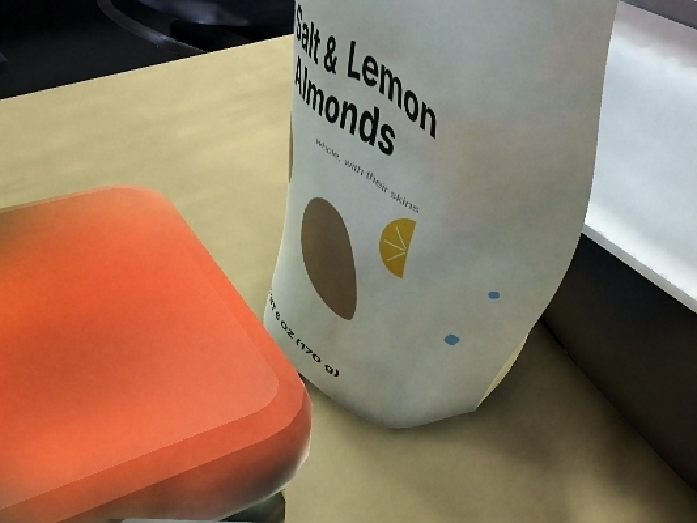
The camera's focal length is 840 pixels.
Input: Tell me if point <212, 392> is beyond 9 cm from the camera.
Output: Yes.
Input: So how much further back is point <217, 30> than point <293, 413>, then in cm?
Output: 136.2
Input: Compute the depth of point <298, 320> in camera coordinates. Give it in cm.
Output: 25.4
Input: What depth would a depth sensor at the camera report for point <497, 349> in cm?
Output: 22.7
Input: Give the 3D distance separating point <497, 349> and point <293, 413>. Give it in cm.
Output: 10.4
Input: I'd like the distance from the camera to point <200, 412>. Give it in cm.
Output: 13.3
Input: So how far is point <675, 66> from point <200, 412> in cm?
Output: 17.1
